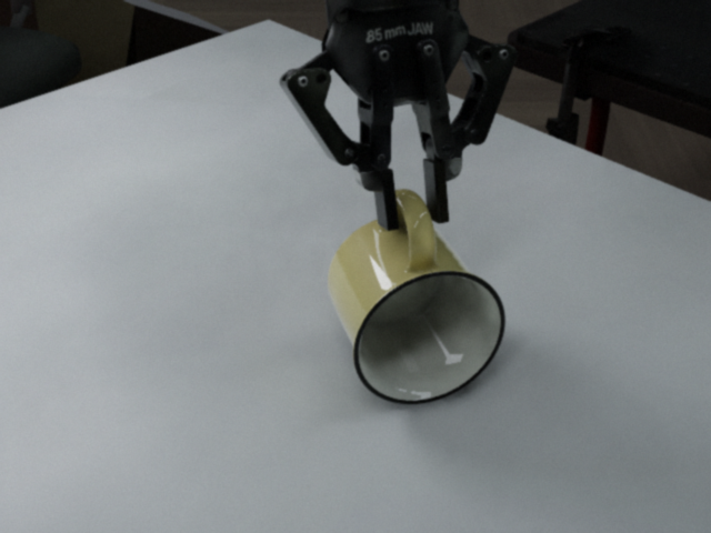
Find the depth of the yellow cup at [449, 315].
[a] 59.9 centimeters [b] 29.4 centimeters [c] 14.5 centimeters [d] 121.8 centimeters
a
Range to the spot at pixel [404, 164]?
[a] 120.9 centimeters [b] 80.6 centimeters
b
Range to the spot at pixel [256, 235]?
[a] 37.0 centimeters [b] 71.8 centimeters
b
Relative to the camera, is the spot at pixel [707, 322] nearer than the spot at pixel [291, 454]?
[a] Yes [b] No
b
Find the depth of the spot at pixel [294, 72].
[a] 232.4 centimeters [b] 48.8 centimeters [c] 106.4 centimeters
b
